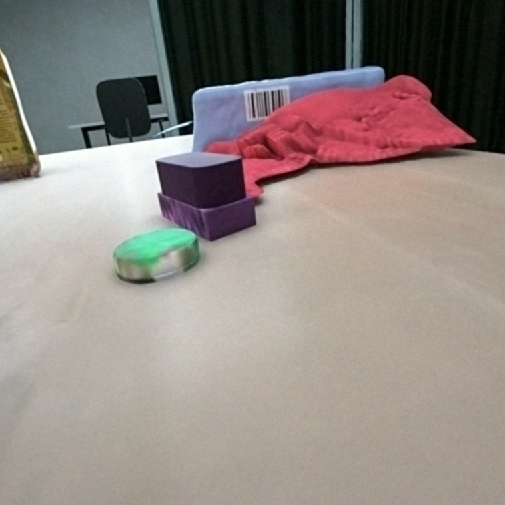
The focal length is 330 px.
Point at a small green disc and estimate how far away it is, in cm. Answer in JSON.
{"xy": [172, 257], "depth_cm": 12.9}
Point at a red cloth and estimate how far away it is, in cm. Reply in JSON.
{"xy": [343, 130], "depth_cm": 29.4}
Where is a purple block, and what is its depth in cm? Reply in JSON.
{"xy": [220, 208], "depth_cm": 15.9}
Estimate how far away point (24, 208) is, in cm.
27.5
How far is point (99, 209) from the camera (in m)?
0.245
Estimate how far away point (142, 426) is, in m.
0.070
